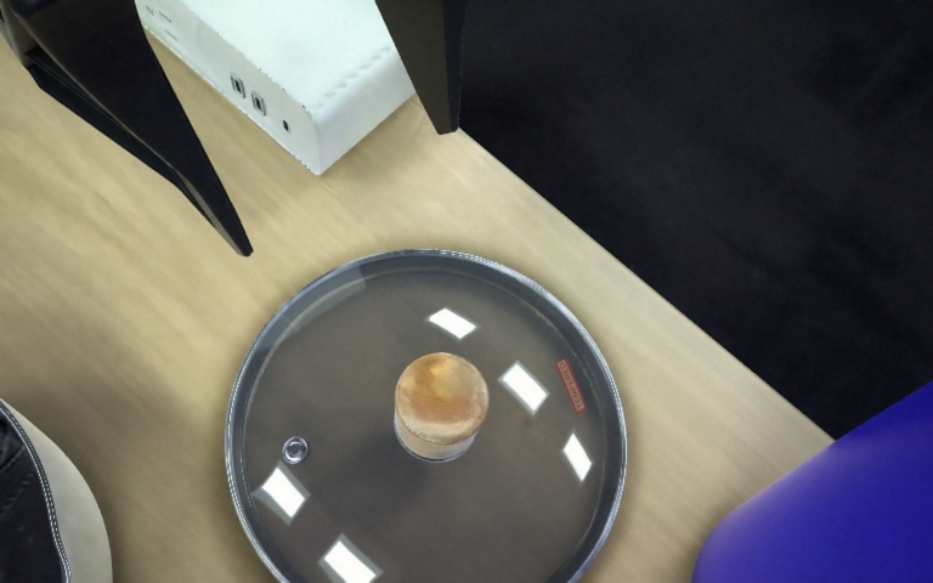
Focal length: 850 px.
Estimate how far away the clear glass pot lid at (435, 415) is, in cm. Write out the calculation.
Real size ≈ 17.0 cm
Endpoints: (226, 415), (624, 415)
Size in pixels = 624 - 226 = 398 px
Depth = focal length * real size / size in pixels = 850 * 17.0 / 398 = 36.3 cm
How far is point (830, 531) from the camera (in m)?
0.235
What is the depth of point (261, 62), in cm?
36.7
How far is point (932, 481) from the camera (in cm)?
19.1
